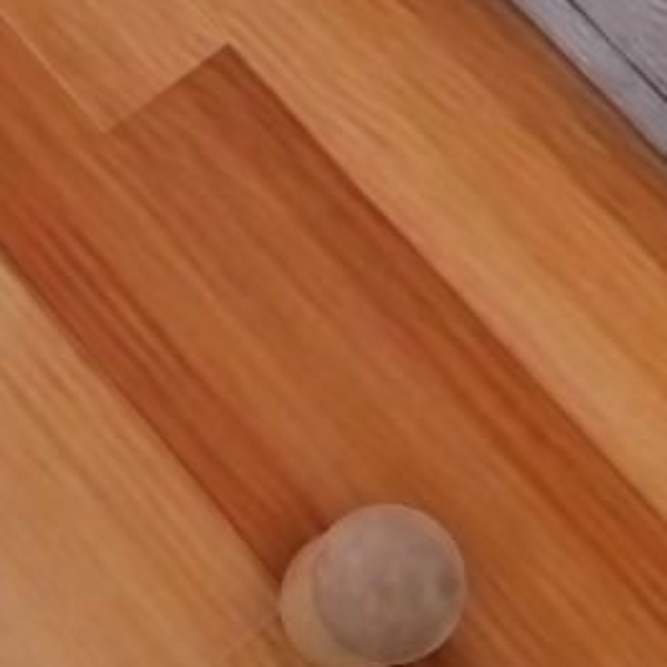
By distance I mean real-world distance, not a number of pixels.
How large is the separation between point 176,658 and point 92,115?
0.329 ft

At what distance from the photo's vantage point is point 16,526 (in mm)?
203

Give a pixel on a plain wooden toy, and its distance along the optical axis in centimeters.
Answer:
(363,571), 14.7 centimeters

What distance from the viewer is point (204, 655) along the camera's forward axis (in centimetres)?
20.0

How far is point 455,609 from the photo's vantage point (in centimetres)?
15.0

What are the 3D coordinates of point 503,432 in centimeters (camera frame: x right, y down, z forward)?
(3.0, 1.8, 21.4)

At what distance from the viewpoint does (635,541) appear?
21.1 cm

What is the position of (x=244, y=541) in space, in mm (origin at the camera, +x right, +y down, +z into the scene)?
(-15, 36, 206)

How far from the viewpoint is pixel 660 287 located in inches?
8.81

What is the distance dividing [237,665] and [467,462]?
0.174 feet

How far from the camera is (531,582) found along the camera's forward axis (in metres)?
0.21

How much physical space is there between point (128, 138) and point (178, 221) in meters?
0.02

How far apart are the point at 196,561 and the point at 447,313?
6.3 cm

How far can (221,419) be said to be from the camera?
211 millimetres

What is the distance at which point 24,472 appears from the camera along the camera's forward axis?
0.21 m
